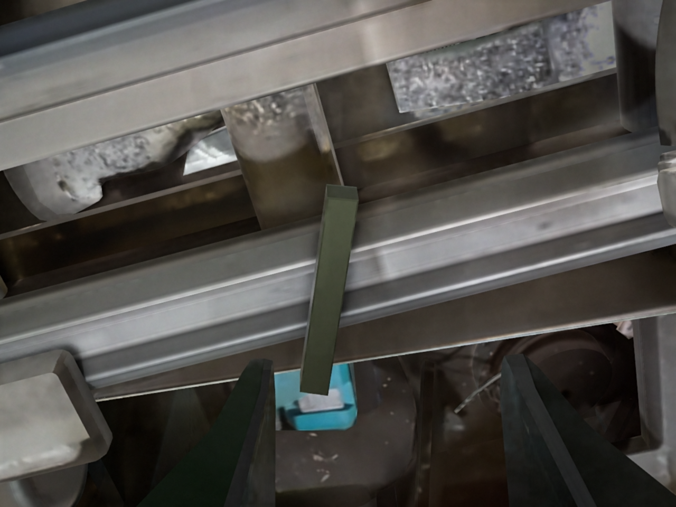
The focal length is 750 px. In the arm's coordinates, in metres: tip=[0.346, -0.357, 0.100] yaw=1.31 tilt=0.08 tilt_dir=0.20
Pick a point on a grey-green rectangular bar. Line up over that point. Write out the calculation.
Grey-green rectangular bar: pixel (318, 332)
Spot straight below the gripper: (357, 200)
Error right in the picture ≈ -0.015 m
Error up in the picture ≈ -0.056 m
Picture right, in the arm's axes = (cos(yaw), sin(yaw)) = (cos(1.31), sin(1.31)) = (0.258, 0.966)
Picture up, in the arm's axes = (-sin(yaw), cos(yaw)) = (-0.966, 0.258)
Move = error right · picture right + error up · picture up = -0.015 · (0.258, 0.966) + (-0.056) · (-0.966, 0.258) = (0.050, -0.029) m
New position = tip + move = (0.346, -0.357) + (0.050, -0.029) = (0.396, -0.386) m
Length of the move = √(0.050² + (-0.029)²) = 0.058 m
Lined up before the move (within 0.02 m)? 0.058 ≥ 0.02, so no
